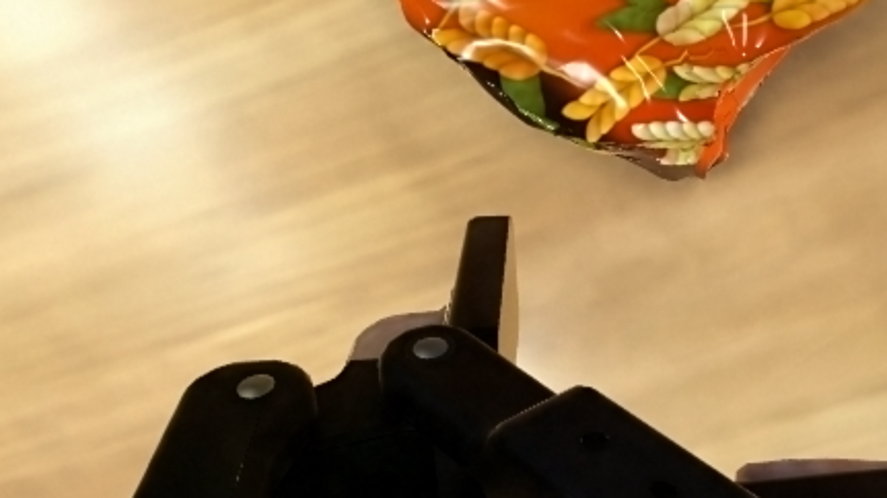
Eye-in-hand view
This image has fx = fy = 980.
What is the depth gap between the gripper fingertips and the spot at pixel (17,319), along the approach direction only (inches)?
The spot at pixel (17,319) is 3.1 inches ahead.
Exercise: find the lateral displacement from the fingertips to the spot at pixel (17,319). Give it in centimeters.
17.6 centimeters left, more or less.
